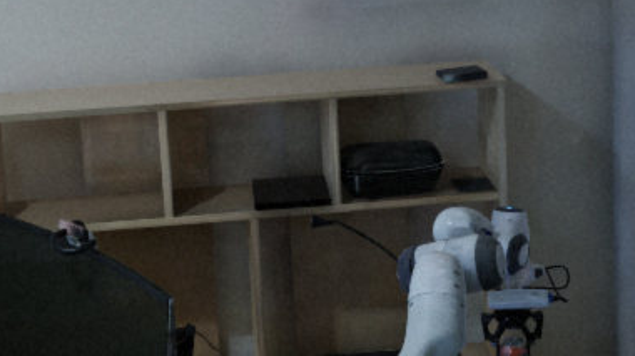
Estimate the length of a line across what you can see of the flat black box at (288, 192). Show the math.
True size ≈ 18.4 cm
Opposite edges: (252, 195), (329, 190)
Size in pixels = √((329 − 252)² + (195 − 190)²) = 77 px
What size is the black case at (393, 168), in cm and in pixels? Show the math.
True size ≈ 24.6 cm
Opposite edges: (341, 172), (444, 165)
Size in pixels = √((444 − 341)² + (172 − 165)²) = 103 px
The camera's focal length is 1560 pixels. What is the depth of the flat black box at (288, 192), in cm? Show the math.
Depth = focal length × true size / size in pixels = 1560 × 18.4 / 77 = 372.8 cm
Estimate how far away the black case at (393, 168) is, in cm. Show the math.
Depth = focal length × true size / size in pixels = 1560 × 24.6 / 103 = 372.6 cm
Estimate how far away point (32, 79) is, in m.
3.83
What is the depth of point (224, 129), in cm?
390.8
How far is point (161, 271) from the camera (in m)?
3.91
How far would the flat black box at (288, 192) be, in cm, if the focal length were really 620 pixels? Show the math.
Depth = focal length × true size / size in pixels = 620 × 18.4 / 77 = 148.2 cm
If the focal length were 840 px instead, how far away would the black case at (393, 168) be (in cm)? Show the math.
Depth = focal length × true size / size in pixels = 840 × 24.6 / 103 = 200.6 cm
